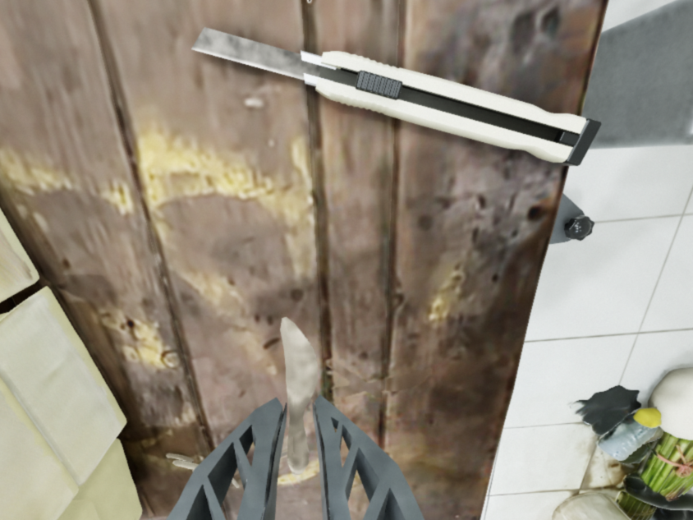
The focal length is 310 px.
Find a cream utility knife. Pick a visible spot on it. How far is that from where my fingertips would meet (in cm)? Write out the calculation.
Where the fingertips would meet: pixel (299, 408), depth ≈ 12.0 cm
Cream utility knife: pixel (462, 108), depth ≈ 14.5 cm
Forward = object depth − fingertip depth = 14.5 − 12.0 = 2.5 cm
Right of the fingertips ≈ 7.5 cm
Down from the fingertips ≈ -13.0 cm
Straight-line distance = √(forward² + right² + down²) = √(2.5² + 7.5² + (-13.0)²) = 15.2 cm
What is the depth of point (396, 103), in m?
0.141
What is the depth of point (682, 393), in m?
1.045
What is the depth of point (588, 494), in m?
1.387
